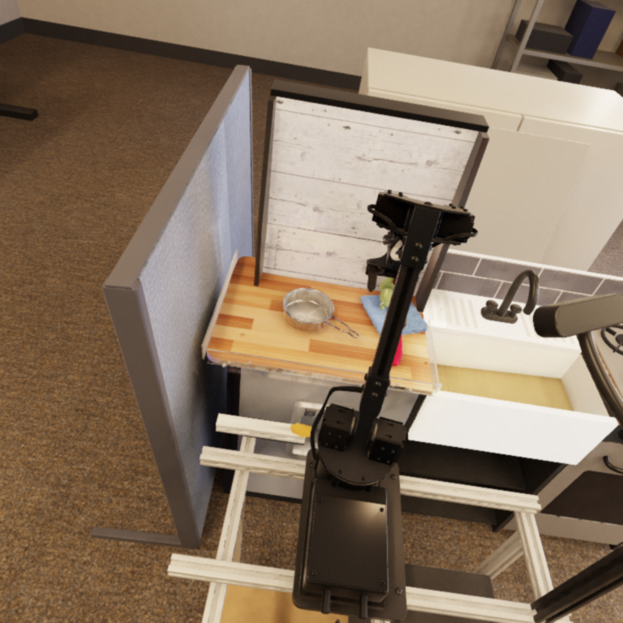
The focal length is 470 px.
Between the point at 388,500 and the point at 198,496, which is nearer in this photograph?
the point at 388,500

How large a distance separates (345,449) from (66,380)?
1.057m

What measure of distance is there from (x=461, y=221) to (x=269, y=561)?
35.86 inches

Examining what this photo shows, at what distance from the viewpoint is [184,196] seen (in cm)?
68.6

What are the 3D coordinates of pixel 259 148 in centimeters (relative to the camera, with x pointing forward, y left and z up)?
(256.2, 28.8, 89.5)

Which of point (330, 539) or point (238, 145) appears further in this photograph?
point (238, 145)

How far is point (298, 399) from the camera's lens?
0.866 metres

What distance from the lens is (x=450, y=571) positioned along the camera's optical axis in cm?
66.8

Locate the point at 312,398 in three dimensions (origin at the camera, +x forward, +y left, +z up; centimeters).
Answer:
(86.0, -0.2, -16.1)

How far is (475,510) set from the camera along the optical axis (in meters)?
1.177

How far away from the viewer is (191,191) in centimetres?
71.8

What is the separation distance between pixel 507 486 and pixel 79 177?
6.836 ft

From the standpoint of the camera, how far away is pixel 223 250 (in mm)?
1018

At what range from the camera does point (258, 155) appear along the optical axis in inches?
98.59

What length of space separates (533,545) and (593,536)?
0.666 m

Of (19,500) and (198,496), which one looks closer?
(198,496)

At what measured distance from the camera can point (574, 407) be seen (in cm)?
91.9
